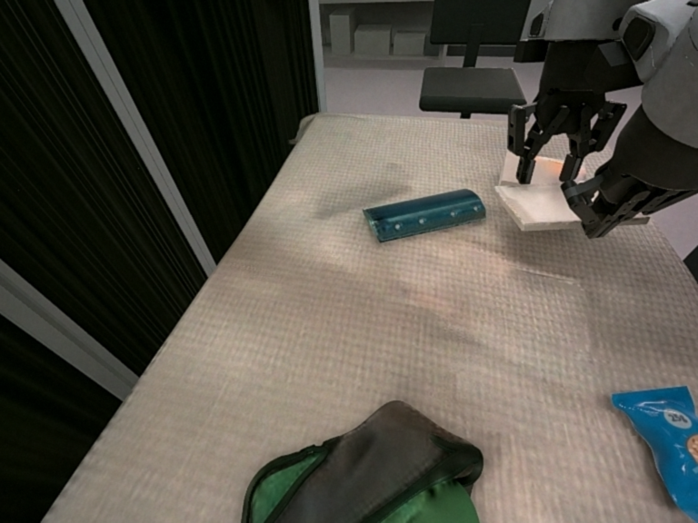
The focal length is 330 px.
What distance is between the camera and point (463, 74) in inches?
62.66

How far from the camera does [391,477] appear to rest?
278mm

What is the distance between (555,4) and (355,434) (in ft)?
1.610

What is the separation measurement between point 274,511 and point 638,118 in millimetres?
401

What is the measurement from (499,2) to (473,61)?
24.0cm

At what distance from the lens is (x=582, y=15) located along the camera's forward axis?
342 mm

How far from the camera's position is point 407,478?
0.909 feet

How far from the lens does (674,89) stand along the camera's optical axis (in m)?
0.202

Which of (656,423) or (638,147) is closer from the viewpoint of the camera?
(638,147)

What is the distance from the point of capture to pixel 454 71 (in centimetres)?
163.1

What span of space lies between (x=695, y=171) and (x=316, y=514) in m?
0.370

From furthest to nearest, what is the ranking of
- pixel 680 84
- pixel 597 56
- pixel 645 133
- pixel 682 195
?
1. pixel 682 195
2. pixel 597 56
3. pixel 645 133
4. pixel 680 84

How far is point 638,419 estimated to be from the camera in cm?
28.7

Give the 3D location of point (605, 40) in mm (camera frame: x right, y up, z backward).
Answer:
(271, 234, -353)

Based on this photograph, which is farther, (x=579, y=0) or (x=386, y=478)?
(x=579, y=0)

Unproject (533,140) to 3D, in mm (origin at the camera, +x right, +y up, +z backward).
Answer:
(248, 162, -448)

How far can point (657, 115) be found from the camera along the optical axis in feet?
0.712

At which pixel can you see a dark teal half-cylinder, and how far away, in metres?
(397, 218), 0.481 metres
